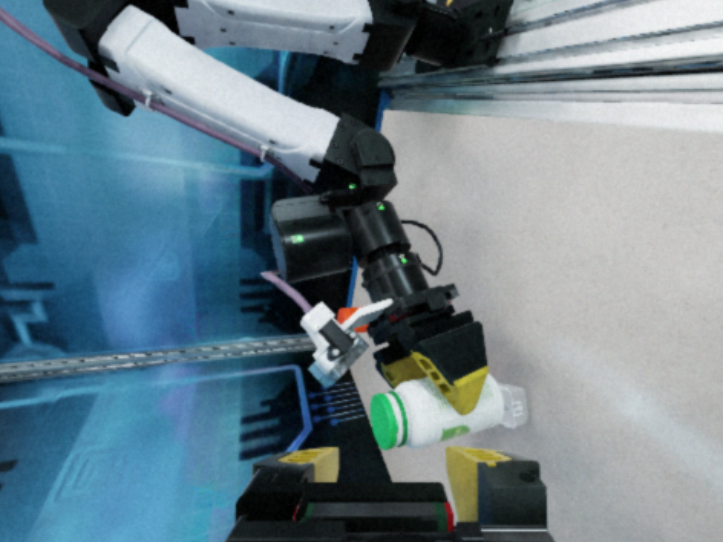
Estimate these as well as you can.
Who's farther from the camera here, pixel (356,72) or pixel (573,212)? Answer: pixel (356,72)
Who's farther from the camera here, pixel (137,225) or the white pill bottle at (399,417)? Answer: pixel (137,225)
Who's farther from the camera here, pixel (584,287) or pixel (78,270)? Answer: pixel (78,270)
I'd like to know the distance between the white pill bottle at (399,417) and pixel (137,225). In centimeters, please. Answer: 73.9 cm
